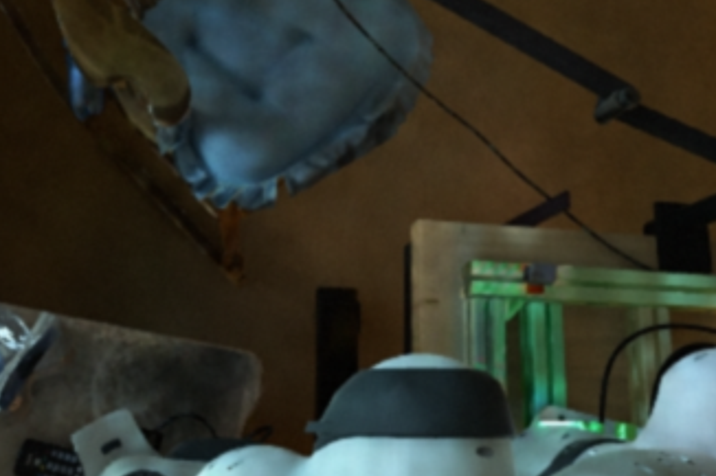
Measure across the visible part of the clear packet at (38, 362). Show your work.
Real size ≈ 12.3 cm
Endpoints: (1, 416), (64, 327)
Size in pixels = √((64 - 1)² + (416 - 327)²) = 109 px
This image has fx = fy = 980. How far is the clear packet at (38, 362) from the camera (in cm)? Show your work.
Depth = focal length · real size / size in pixels = 980 · 12.3 / 109 = 110.6 cm
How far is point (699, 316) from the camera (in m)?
1.23
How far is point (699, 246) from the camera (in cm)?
123.8
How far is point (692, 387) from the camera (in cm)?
74.9
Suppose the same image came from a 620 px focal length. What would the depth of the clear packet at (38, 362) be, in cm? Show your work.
Depth = focal length · real size / size in pixels = 620 · 12.3 / 109 = 70.0 cm
